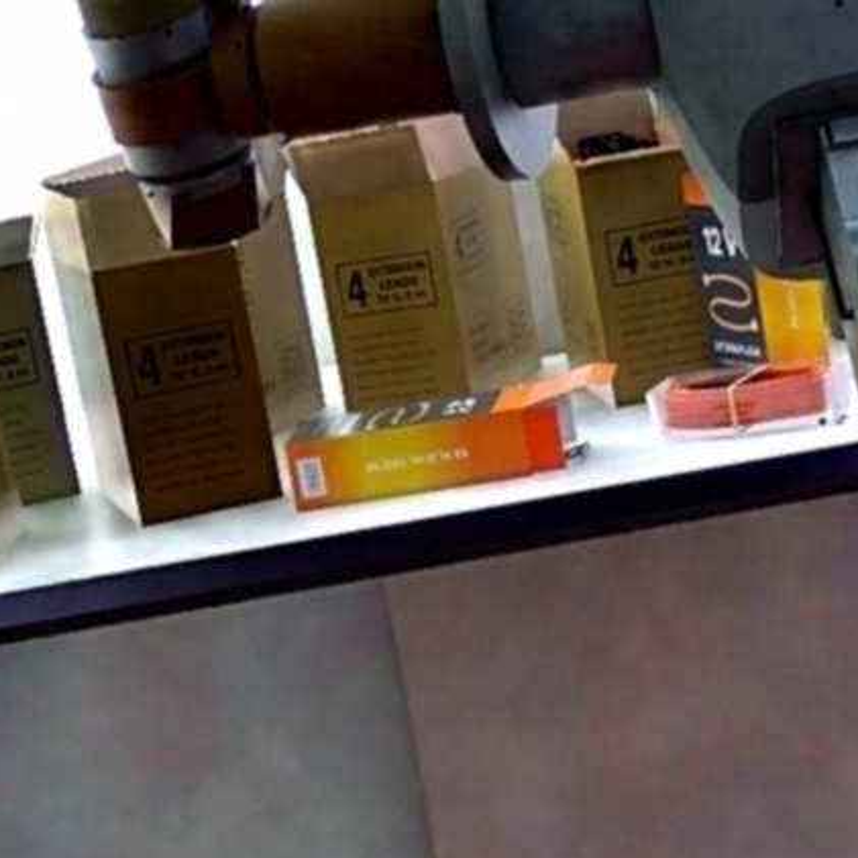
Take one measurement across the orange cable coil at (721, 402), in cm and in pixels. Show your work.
True span ≈ 15.2 cm
Endpoints: (650, 411), (849, 387)
Span in pixels = √((849 - 650)² + (411 - 387)²) = 200 px
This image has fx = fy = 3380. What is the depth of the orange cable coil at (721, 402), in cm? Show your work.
Distance = focal length · true span / span in pixels = 3380 · 15.2 / 200 = 256.9 cm
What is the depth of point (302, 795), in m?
3.43
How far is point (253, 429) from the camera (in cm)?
259.3
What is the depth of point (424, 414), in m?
2.55
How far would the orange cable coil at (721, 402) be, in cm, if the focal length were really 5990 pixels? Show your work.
Distance = focal length · true span / span in pixels = 5990 · 15.2 / 200 = 455.2 cm
